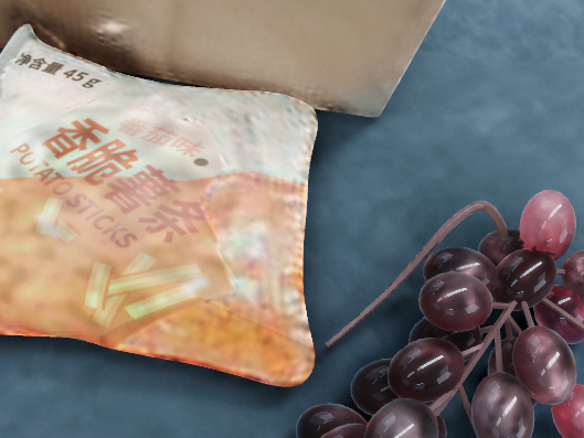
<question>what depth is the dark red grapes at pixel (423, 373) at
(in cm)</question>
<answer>20.9 centimetres.</answer>
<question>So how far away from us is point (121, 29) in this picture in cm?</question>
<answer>25.3 centimetres.</answer>
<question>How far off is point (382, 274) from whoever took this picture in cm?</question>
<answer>25.4 centimetres.</answer>
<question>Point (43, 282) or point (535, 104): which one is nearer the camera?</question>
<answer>Point (43, 282).</answer>
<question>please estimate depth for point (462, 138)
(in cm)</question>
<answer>28.2 centimetres.</answer>
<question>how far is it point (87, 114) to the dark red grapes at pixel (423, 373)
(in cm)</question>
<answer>12.6 centimetres.</answer>
